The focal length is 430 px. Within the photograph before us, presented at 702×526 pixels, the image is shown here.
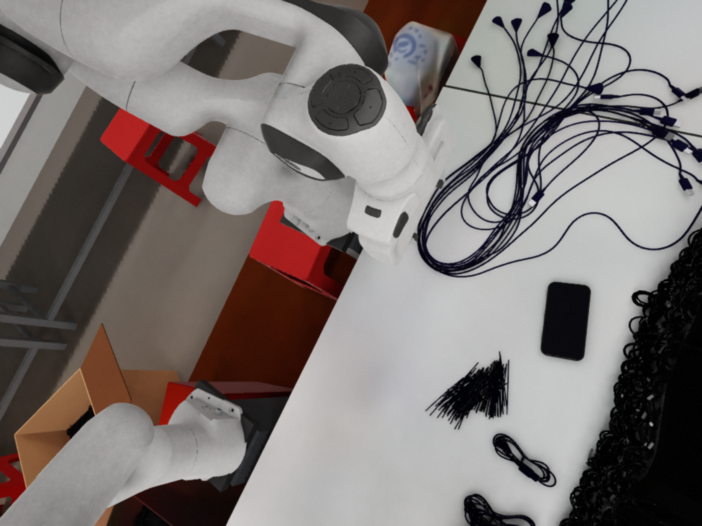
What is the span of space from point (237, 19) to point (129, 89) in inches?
9.88

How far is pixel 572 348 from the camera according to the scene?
773mm

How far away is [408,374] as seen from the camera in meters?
0.89

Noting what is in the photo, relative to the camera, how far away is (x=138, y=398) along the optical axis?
1795 mm

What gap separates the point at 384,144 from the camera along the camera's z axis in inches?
15.53

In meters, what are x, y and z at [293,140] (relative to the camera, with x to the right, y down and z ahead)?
(-0.060, -0.126, 0.443)

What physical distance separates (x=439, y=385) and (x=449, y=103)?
0.64m

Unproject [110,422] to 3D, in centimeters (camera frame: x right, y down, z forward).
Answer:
(-38.2, 25.4, 68.3)

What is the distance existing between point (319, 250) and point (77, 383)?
1.18 m

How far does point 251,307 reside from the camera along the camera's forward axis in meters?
2.01

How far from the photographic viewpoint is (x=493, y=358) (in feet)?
2.73

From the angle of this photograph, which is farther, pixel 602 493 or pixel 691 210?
pixel 691 210

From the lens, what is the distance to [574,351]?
770 mm

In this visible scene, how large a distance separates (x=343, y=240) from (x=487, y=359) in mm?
411

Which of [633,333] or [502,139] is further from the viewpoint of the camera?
[502,139]

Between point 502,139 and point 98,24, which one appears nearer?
point 98,24

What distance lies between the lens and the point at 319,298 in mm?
1874
